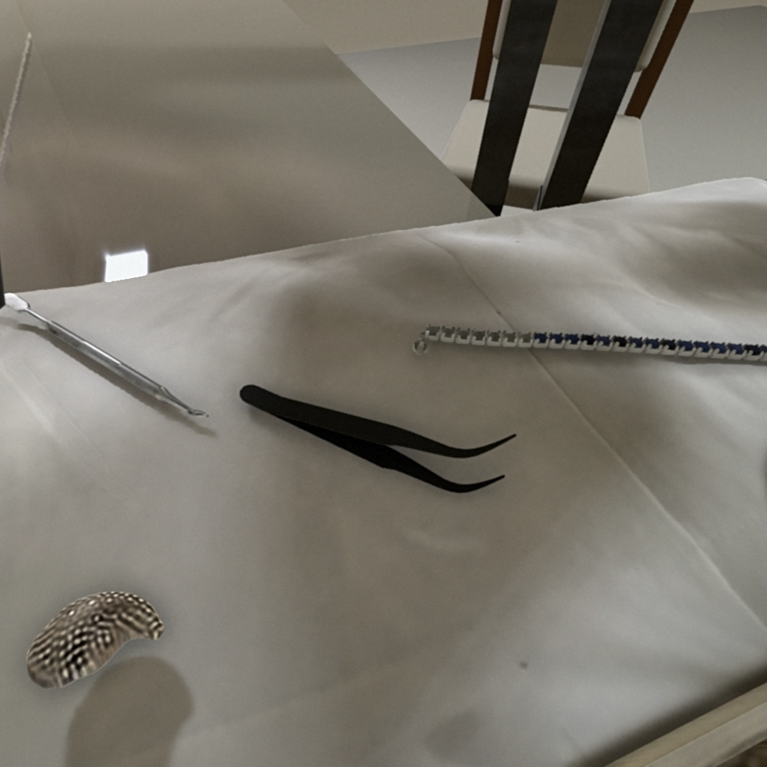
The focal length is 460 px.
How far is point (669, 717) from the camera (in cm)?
11.3
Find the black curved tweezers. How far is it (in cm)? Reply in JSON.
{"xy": [362, 434], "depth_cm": 15.3}
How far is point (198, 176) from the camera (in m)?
0.360
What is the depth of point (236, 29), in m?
0.627
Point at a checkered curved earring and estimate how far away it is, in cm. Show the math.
Pixel: (98, 639)
Edges: (70, 603), (104, 665)
Apparent size = √((104 - 70)² + (665 - 603)²) = 71 px
Real size ≈ 1.7 cm
Depth = focal length · real size / apparent size = 460 · 1.7 / 71 = 11.0 cm
